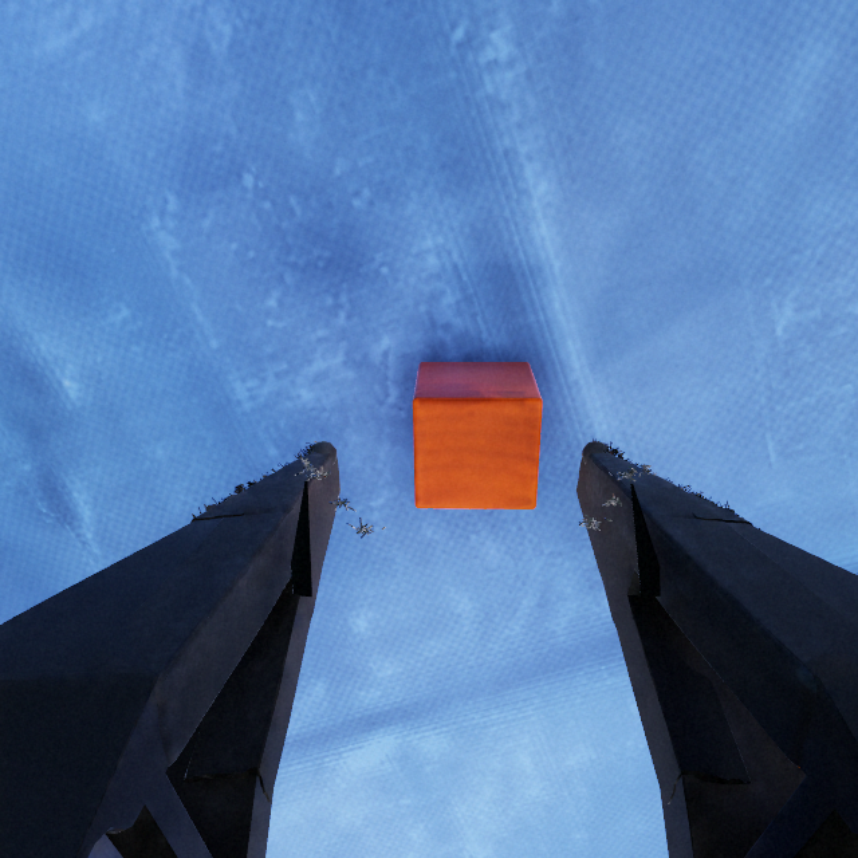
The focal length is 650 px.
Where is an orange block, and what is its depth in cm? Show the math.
Location: (457, 465)
Endpoints: (477, 361), (477, 509)
Span in pixels = 509 - 361 = 148 px
True span ≈ 3.3 cm
Distance from the camera = focal length × true span / span in pixels = 650 × 3.3 / 148 = 14.5 cm
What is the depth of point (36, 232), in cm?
14.2
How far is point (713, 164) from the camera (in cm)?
13.2
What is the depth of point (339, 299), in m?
0.145
